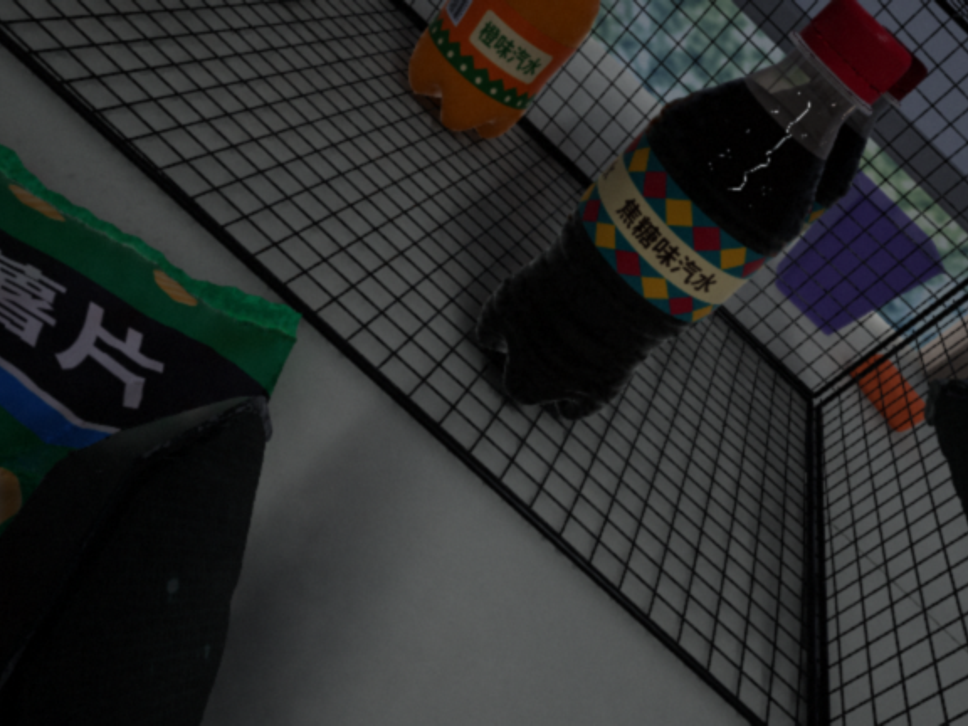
Q1. Could you tell me the width of the cola bottle near column 718, row 143? Answer in a sentence.
A1. The true width of the cola bottle near column 718, row 143 is 2.2 inches.

Q2. How long is the cola bottle near column 718, row 143 at its longest point? Answer in a sentence.
A2. In the real world, the longest dimension of the cola bottle near column 718, row 143 is about 5.4 inches.

